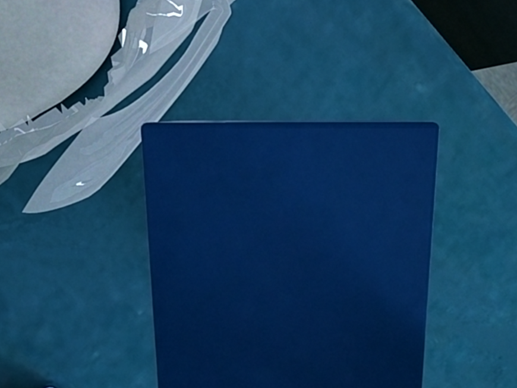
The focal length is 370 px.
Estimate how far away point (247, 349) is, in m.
0.070
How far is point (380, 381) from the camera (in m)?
0.072
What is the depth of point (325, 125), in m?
0.063
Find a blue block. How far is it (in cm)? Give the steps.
Pixel: (258, 375)
Endpoints: (152, 302), (427, 302)
Size in the image = 427 - 152 = 275 px
Real size: about 5.0 cm
Distance from the camera = focal length * real size / size in the image = 370 * 5.0 / 275 = 6.7 cm
